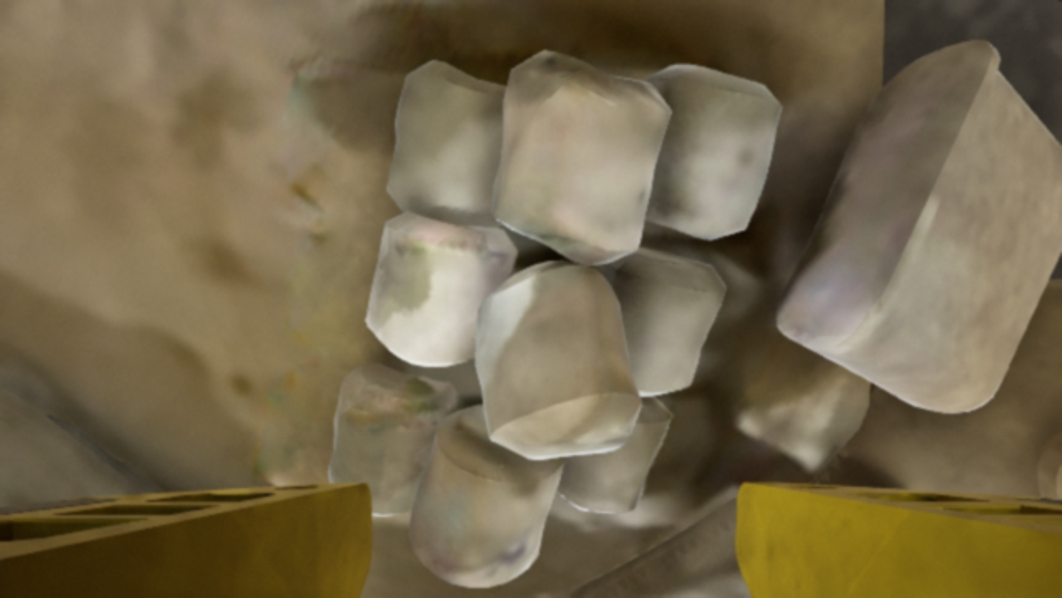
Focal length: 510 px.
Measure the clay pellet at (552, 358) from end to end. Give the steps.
Real span ≈ 5.1 cm
Endpoints: (534, 264), (572, 454)
Span in pixels = √((572 − 534)² + (454 − 264)²) = 194 px
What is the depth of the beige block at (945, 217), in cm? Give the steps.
Real span ≈ 8.4 cm
Endpoints: (870, 381), (1008, 82)
Span in pixels = √((1008 − 870)² + (381 − 82)²) = 329 px
Distance from the camera = focal length × real span ÷ span in pixels = 510 × 8.4 ÷ 329 = 13.0 cm
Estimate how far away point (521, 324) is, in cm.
12.8
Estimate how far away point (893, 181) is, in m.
0.13
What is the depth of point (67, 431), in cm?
21.9
